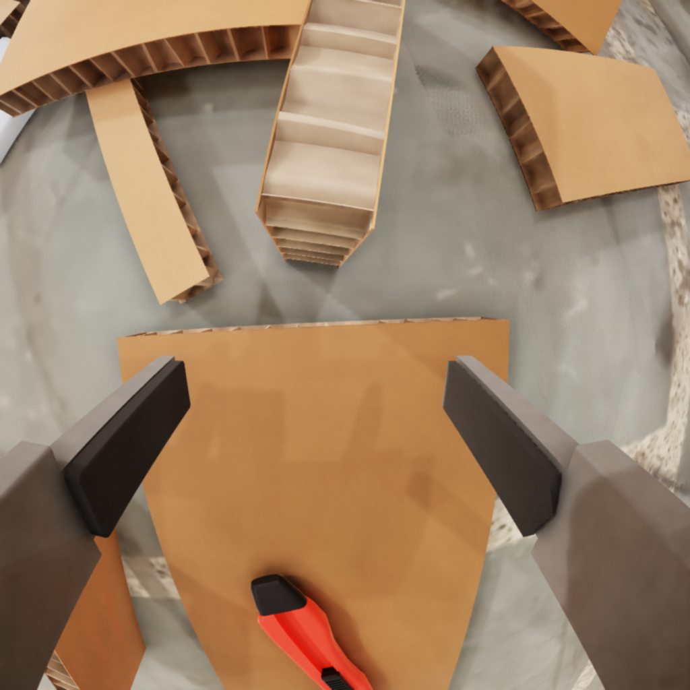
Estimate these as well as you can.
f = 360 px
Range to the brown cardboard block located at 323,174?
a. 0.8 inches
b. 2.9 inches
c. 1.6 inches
b. 2.9 inches
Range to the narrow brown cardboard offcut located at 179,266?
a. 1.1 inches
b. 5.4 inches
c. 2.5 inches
b. 5.4 inches
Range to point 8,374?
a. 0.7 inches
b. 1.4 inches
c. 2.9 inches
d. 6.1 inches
d. 6.1 inches
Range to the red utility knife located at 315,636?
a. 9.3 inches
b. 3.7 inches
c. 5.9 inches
c. 5.9 inches
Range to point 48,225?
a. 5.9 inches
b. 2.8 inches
a. 5.9 inches
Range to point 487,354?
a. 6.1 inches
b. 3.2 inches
a. 6.1 inches
